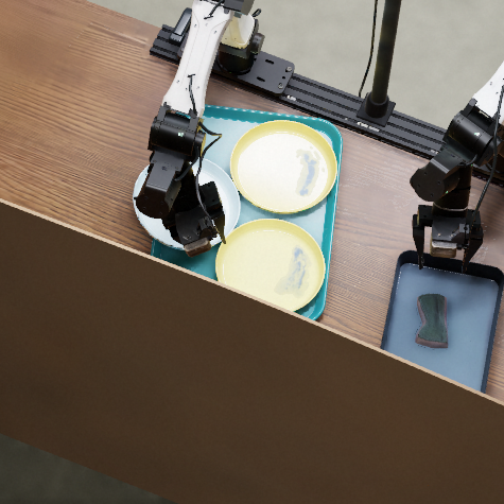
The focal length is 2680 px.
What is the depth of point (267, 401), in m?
3.907
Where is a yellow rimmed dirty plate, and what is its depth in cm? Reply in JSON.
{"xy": [277, 175], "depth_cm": 459.9}
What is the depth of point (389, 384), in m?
3.698
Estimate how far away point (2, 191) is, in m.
4.563
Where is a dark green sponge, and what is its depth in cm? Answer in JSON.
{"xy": [437, 315], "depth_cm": 446.0}
